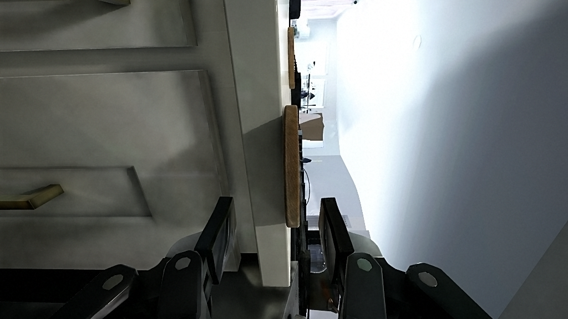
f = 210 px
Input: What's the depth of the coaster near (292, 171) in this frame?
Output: 0.126 m.
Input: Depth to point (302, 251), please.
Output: 0.292 m.
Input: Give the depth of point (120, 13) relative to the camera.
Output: 0.138 m.
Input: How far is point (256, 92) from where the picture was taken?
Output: 0.137 m.
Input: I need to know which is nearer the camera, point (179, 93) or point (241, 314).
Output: Point (179, 93).
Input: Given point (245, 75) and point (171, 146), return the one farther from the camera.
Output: Point (171, 146).
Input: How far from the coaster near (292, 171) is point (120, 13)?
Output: 0.155 m.
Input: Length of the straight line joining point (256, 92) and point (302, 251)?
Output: 0.237 m.
